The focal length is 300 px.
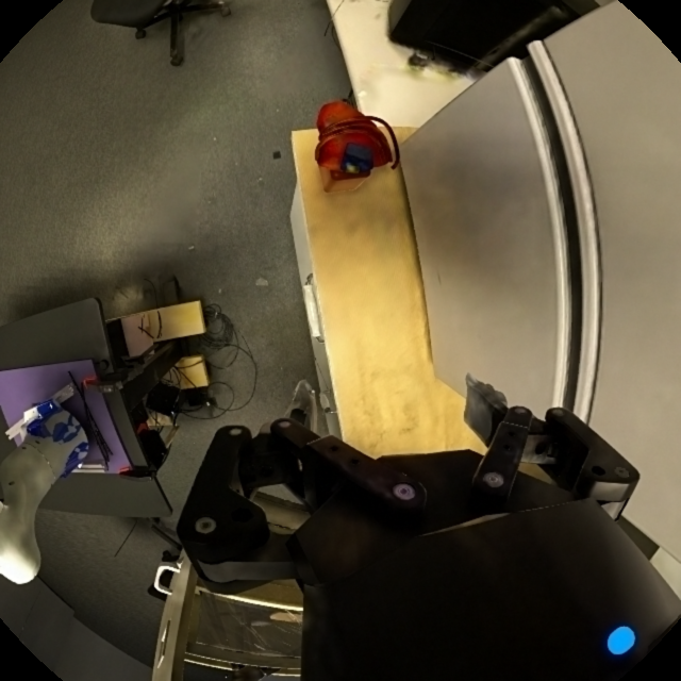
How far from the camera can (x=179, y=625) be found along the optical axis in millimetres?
147

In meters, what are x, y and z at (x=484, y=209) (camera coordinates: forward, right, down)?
(0.263, 0.146, -0.133)

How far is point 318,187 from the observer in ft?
1.42

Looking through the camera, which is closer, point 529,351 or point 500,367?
point 529,351

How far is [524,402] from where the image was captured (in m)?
0.27

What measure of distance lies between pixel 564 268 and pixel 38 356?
0.96m

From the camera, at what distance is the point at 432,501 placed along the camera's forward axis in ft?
0.23

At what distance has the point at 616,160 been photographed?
0.11 meters

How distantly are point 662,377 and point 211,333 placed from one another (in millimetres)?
1448

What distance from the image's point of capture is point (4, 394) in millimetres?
449

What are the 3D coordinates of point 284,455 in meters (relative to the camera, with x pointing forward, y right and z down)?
(0.103, -0.020, 0.042)

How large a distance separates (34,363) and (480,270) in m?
0.94

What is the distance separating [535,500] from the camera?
6.4 cm

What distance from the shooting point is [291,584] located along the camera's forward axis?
271 mm

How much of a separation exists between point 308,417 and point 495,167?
0.27 meters

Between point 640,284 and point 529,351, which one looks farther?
point 529,351

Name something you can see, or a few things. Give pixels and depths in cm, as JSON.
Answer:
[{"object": "office chair", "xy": [173, 50], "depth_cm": 83.0}]

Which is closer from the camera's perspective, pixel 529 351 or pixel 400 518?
pixel 400 518
